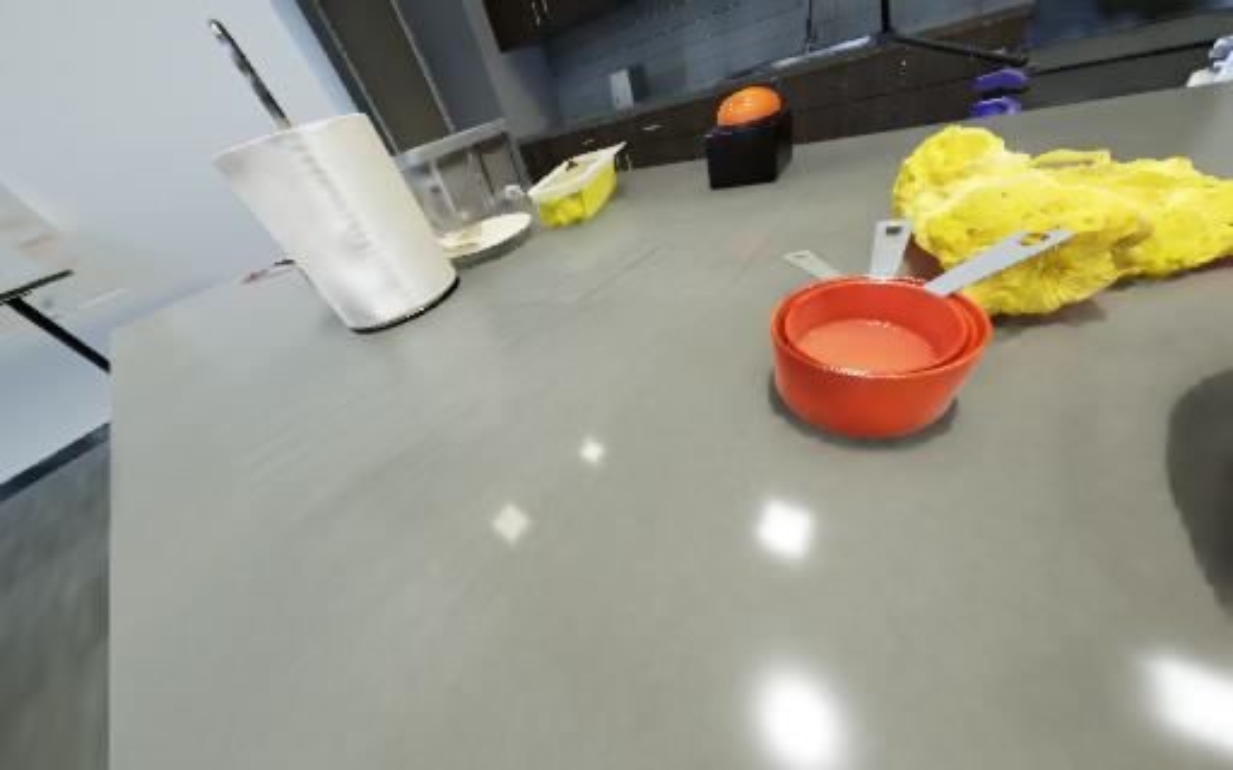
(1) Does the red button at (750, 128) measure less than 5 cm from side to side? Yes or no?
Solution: No
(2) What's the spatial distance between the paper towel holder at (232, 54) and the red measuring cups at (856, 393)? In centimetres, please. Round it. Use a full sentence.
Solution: The actual distance between the paper towel holder at (232, 54) and the red measuring cups at (856, 393) is close to 62 cm.
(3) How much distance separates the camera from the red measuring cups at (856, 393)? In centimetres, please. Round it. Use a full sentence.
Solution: The camera depth at the red measuring cups at (856, 393) is 17 cm.
